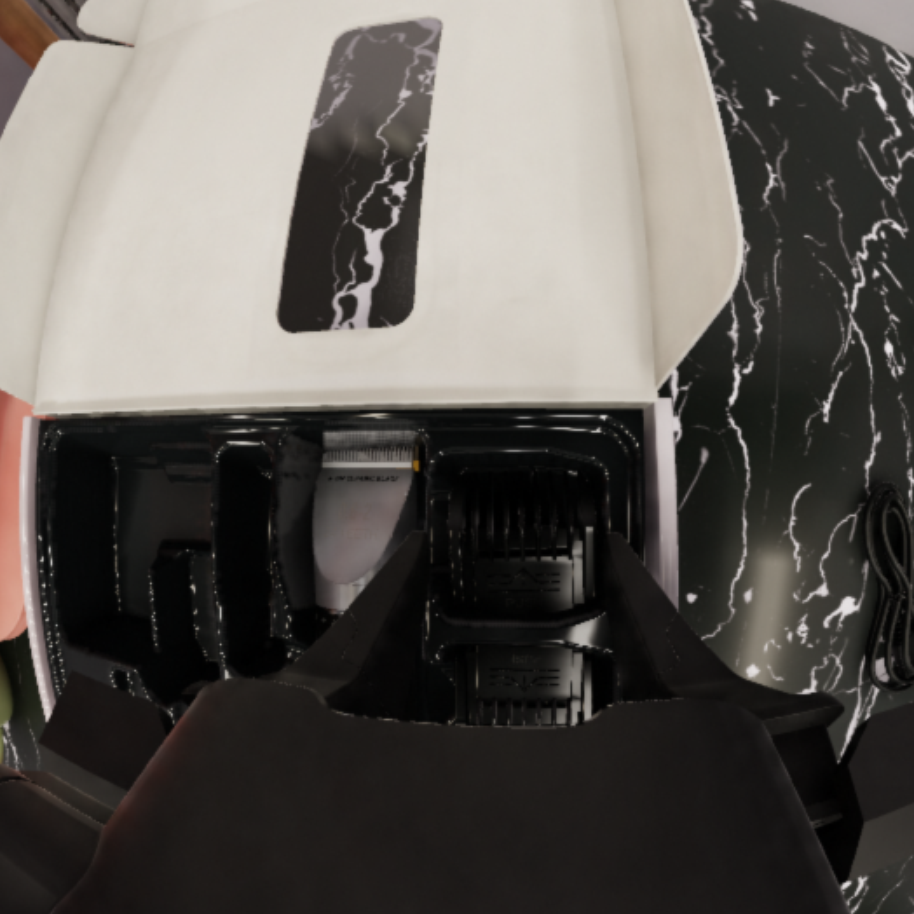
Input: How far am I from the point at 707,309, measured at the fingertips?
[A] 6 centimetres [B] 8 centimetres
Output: [B] 8 centimetres
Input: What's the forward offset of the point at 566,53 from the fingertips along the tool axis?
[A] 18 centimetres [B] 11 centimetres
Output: [B] 11 centimetres
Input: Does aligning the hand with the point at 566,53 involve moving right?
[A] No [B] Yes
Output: [B] Yes
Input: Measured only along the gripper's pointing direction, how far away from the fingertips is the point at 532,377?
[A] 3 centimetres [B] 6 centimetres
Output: [A] 3 centimetres
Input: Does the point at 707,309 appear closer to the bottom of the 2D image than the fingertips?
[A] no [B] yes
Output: [A] no
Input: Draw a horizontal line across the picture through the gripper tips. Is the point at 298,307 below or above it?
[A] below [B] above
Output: [B] above
